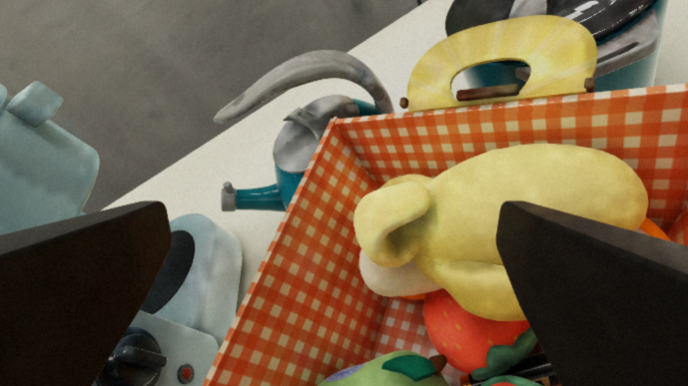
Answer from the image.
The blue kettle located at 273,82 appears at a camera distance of 8.6 inches.
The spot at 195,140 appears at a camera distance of 38.7 inches.
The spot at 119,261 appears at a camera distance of 2.5 inches.
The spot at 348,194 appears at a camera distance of 8.3 inches.
